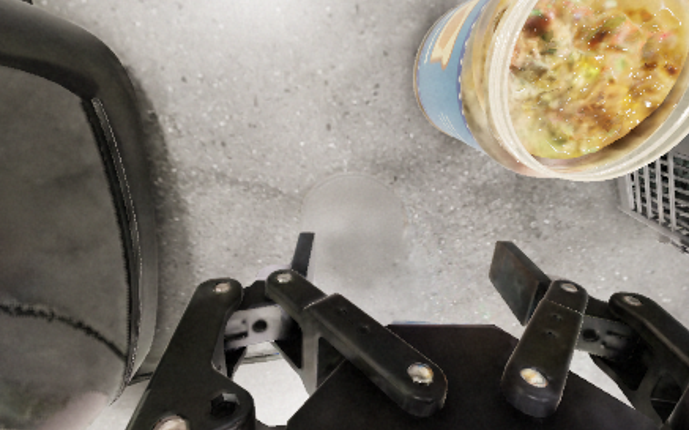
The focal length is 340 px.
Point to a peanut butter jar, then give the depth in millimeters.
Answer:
(530,109), 113 millimeters

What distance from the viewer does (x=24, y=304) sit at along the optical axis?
5.74 inches

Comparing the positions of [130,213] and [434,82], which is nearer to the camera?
[434,82]

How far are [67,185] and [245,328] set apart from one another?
120 millimetres

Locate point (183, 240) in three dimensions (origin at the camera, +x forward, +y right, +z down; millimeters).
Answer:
(250, -116, 19)

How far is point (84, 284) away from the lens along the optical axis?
0.18m

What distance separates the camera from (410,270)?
26.0 centimetres

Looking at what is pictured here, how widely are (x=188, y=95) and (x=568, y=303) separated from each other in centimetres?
22.3

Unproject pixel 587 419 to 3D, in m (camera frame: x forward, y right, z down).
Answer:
(0.071, 0.053, 0.045)

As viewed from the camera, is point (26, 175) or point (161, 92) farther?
point (161, 92)

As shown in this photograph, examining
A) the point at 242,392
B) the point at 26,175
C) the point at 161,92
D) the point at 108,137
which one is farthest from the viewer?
the point at 161,92

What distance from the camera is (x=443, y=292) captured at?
0.27m

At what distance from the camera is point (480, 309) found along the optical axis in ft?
0.90

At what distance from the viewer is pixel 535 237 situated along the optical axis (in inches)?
9.81

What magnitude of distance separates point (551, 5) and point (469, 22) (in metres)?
0.03

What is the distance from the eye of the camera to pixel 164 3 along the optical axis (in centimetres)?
19.5

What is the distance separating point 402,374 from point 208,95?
0.20 meters

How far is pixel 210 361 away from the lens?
8.1 centimetres
